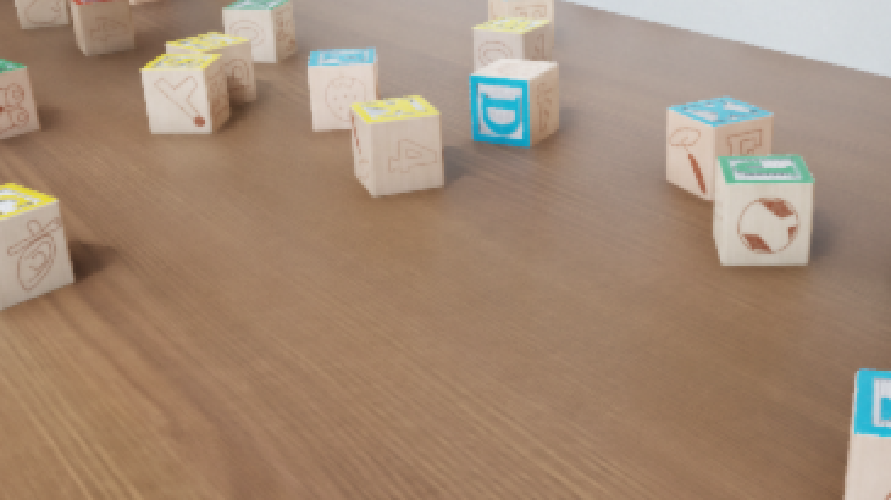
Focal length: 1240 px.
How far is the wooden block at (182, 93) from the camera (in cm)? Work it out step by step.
Physical size: about 3.7 cm
Edges: (144, 93), (227, 93)
Size in the image = 227 - 144 = 83 px
Distance from the camera = focal length * physical size / size in the image = 1240 * 3.7 / 83 = 55.3 cm
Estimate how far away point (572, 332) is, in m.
0.369
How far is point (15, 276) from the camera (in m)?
0.396
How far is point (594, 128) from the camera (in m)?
0.554
